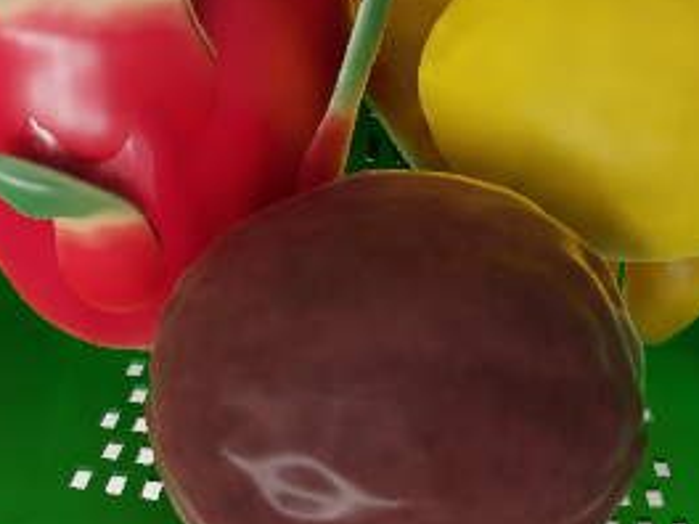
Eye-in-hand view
Input: what's the real distance the dark reddish-brown fruit located at (369,337) to the yellow fake fruit located at (602,93)
Use cm. Tell me briefly.
Output: 5.5 cm or so.
Input: how far is pixel (591,220) from pixel (411,78) in real life
Use cm. Tell me briefly.
Output: Close to 6.0 cm.
Input: Measure the straight-line distance from pixel (173,313) to pixel (385,427). Use cm. Tell me briefly.
Output: That's roughly 3.8 cm.
Input: Give me the range from the camera to the dark reddish-brown fruit located at (369,337). Use cm. Tell me briefly.
Output: Roughly 11.0 cm.
Input: Check whether the distance from the camera to pixel (173,313) is below 9.9 cm.
Output: no
Input: Compare the depth of pixel (385,427) and the yellow fake fruit located at (602,93); which is closer to the camera? Tell me briefly.
Output: Pixel (385,427), by the look of it.
Input: Let me know the depth of pixel (260,258). Use cm. Tell me briefly.
Output: 12.3 cm or so.
